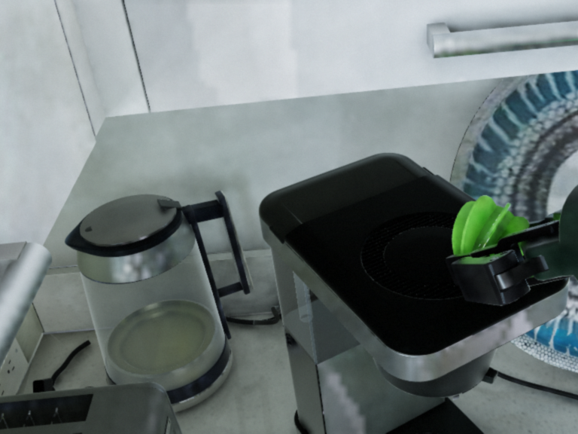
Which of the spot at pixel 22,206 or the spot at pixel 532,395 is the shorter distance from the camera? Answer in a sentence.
The spot at pixel 22,206 is nearer.
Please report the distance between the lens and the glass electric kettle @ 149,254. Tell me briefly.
Depth: 838 millimetres.
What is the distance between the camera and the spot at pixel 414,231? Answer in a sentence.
I'd estimate 625 millimetres.
